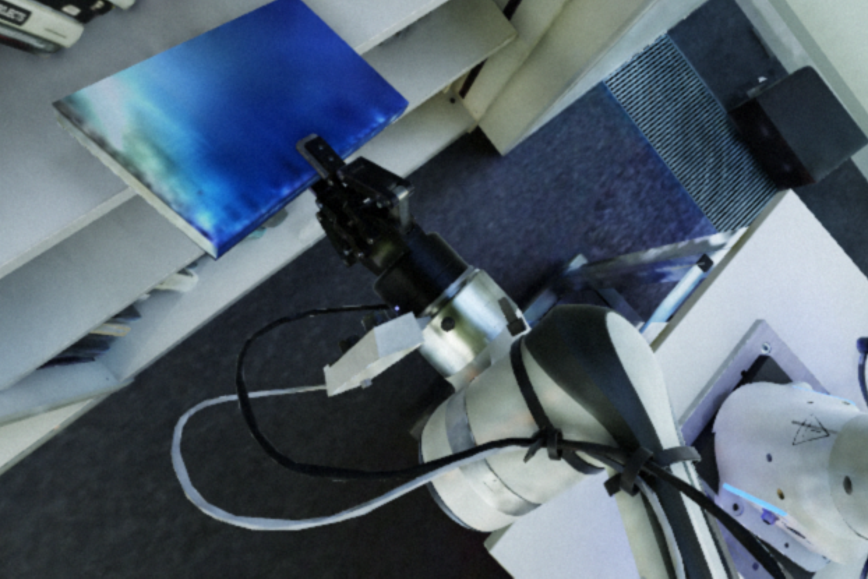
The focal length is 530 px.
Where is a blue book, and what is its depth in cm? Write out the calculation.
Pixel: (163, 123)
Endpoints: (180, 44), (298, 195)
Size in pixels = sqrt((298 - 180)**2 + (195 - 44)**2) = 192 px
Real size ~ 15.5 cm
Distance = focal length * real size / size in pixels = 530 * 15.5 / 192 = 42.8 cm
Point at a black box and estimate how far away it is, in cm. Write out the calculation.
Pixel: (782, 122)
Endpoints: (756, 156), (835, 96)
Size in pixels = sqrt((835 - 756)**2 + (156 - 96)**2) = 99 px
Real size ~ 29.4 cm
Distance = focal length * real size / size in pixels = 530 * 29.4 / 99 = 157.4 cm
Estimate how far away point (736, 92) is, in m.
1.708
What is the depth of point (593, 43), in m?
0.907
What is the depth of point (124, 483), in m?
1.095
